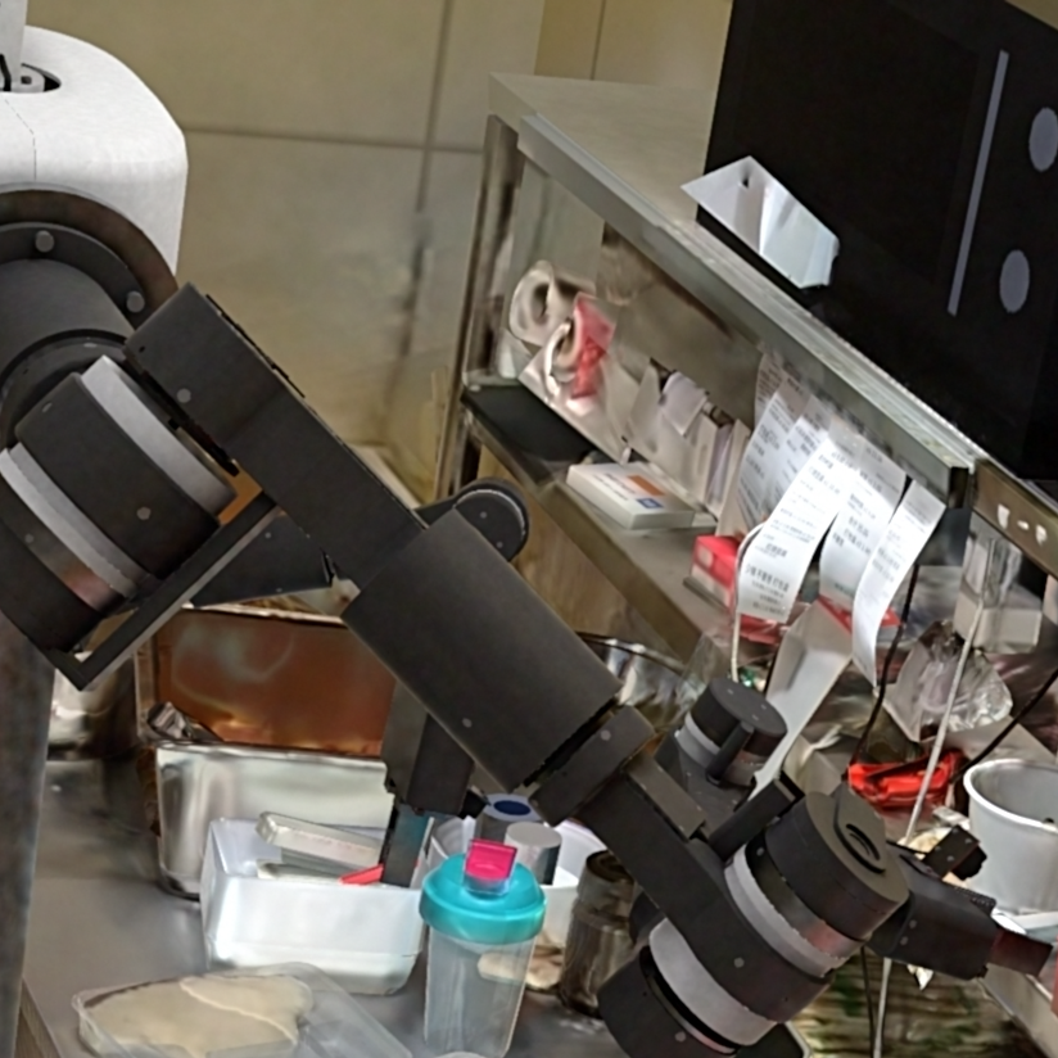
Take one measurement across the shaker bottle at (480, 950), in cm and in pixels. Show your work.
Actual size ≈ 7.6 cm
Edge pixels: (430, 943), (531, 958)
Size in pixels = sqrt((531 - 430)^2 + (958 - 943)^2) = 102 px
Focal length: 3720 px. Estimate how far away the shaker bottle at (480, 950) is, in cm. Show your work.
Depth = focal length * actual size / size in pixels = 3720 * 7.6 / 102 = 277.2 cm
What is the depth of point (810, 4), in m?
2.747
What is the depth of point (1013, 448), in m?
2.457
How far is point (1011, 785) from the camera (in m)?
2.544
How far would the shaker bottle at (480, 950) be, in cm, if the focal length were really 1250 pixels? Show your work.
Depth = focal length * actual size / size in pixels = 1250 * 7.6 / 102 = 93.1 cm
